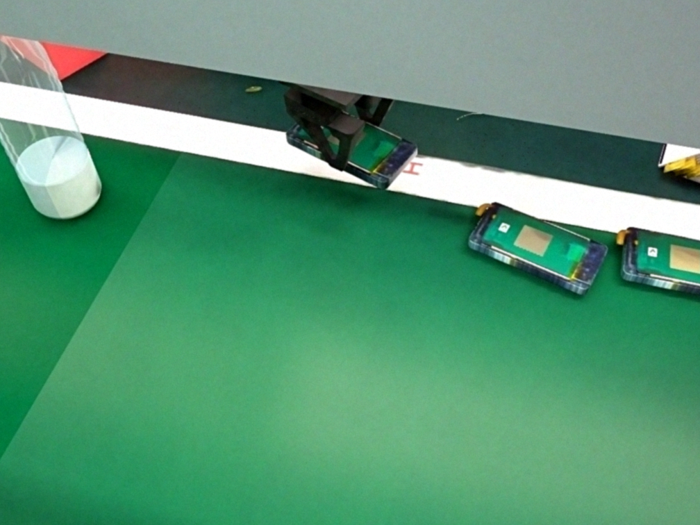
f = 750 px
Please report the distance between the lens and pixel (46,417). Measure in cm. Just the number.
58

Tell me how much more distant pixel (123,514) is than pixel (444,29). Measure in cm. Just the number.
19

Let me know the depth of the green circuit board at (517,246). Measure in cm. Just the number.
66

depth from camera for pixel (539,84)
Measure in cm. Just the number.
35

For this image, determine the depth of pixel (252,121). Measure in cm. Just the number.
79

